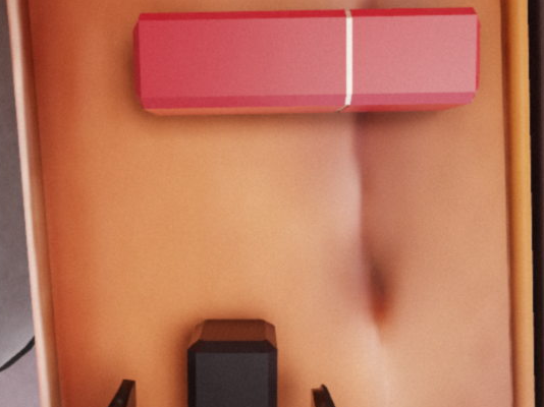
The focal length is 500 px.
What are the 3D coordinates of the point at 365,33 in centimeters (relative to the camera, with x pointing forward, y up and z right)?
(10.7, 3.7, 2.0)

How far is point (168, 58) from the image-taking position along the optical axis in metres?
0.106

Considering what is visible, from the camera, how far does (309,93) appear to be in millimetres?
108

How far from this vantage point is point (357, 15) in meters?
0.107

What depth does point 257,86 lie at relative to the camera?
0.107 meters

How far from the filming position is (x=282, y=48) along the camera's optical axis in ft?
0.350

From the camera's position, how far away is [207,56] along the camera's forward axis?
0.349ft

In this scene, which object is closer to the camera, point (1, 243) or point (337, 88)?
point (337, 88)

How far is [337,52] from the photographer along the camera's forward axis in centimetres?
10.7

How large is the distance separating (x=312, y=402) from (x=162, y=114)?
0.255 feet

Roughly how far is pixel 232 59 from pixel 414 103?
0.041 meters

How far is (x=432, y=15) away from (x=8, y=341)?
1.344 feet

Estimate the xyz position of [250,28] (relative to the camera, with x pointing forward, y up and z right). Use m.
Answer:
(0.106, 0.037, -0.005)

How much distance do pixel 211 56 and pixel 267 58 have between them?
1.2 centimetres

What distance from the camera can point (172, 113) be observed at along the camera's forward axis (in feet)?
0.396

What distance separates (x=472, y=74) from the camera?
10.9 cm

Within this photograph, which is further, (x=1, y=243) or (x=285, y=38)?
(x=1, y=243)

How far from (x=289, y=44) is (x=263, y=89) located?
11mm

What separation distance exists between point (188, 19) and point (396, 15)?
0.044 meters

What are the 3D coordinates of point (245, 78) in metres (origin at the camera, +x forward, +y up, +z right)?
(0.107, 0.027, -0.006)
